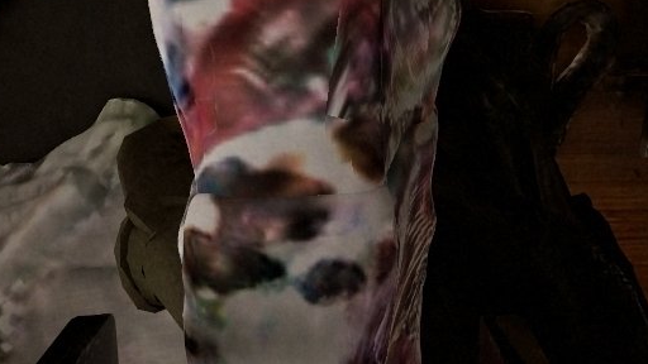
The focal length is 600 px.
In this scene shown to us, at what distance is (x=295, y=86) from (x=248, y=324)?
0.143ft

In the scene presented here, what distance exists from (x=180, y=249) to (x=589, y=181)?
3.244 feet

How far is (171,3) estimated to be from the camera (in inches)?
3.63

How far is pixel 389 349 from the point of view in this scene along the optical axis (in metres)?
0.13

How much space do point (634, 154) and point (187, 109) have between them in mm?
1043

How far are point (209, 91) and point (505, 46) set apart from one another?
83.5 cm

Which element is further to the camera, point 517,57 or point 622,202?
point 622,202

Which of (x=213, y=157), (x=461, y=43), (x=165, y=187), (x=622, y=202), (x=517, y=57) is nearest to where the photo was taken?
(x=213, y=157)

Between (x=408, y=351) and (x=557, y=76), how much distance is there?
0.90m

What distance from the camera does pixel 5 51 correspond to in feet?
1.69

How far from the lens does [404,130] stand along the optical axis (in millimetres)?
125

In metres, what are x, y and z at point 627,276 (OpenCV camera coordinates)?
(0.275, 0.086, 0.534)

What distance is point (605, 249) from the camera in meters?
0.58

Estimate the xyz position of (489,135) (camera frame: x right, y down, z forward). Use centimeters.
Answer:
(24.3, -6.8, 87.1)

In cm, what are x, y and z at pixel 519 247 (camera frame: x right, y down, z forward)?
(16.7, 5.6, 50.8)

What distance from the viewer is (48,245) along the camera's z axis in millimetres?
497

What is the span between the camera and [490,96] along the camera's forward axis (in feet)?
2.92

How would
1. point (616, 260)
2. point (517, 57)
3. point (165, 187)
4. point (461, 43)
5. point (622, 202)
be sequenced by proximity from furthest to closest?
point (622, 202) > point (517, 57) > point (461, 43) > point (616, 260) > point (165, 187)

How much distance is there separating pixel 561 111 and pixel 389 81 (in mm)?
899

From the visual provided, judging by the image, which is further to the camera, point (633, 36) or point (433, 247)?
point (633, 36)

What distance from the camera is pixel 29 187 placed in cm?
51.8

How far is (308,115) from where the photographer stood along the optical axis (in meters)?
0.10

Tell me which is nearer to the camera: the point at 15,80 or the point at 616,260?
the point at 15,80
